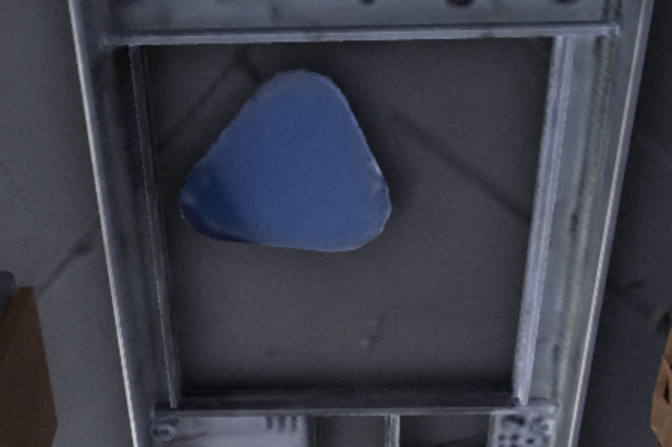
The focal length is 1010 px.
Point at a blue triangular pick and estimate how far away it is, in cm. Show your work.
Location: (261, 195)
Endpoints: (227, 126), (369, 240)
Apparent span = sqrt((369 - 227)^2 + (240 - 126)^2) = 182 px
Physical span ≈ 2.7 cm
Distance from the camera = focal length * physical span / apparent span = 1010 * 2.7 / 182 = 15.0 cm
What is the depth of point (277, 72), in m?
0.14
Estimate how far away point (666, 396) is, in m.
0.14
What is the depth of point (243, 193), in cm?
14.6
